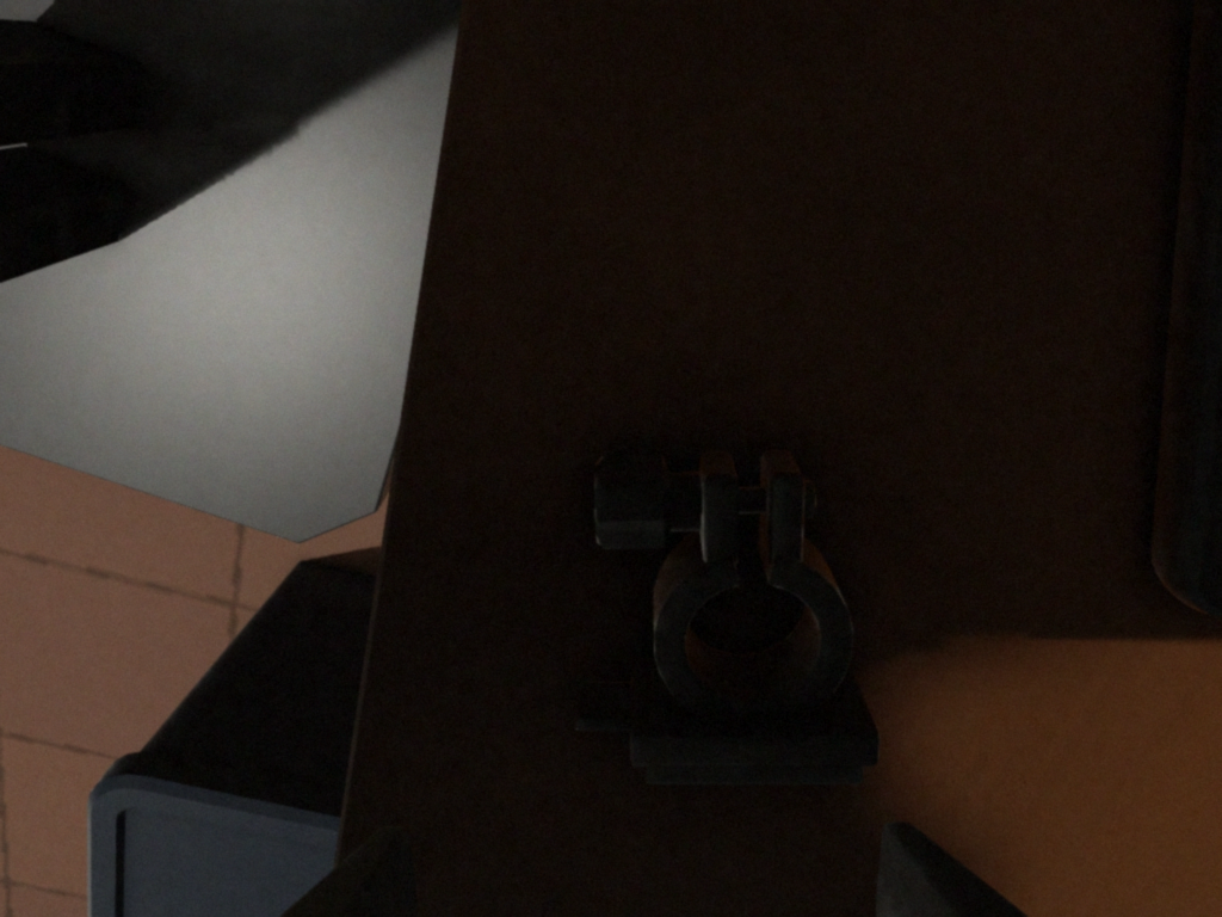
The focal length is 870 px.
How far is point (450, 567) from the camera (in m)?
0.133
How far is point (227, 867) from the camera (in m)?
0.798
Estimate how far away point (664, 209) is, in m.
0.110
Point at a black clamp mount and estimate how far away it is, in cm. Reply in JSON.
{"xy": [809, 718], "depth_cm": 12.1}
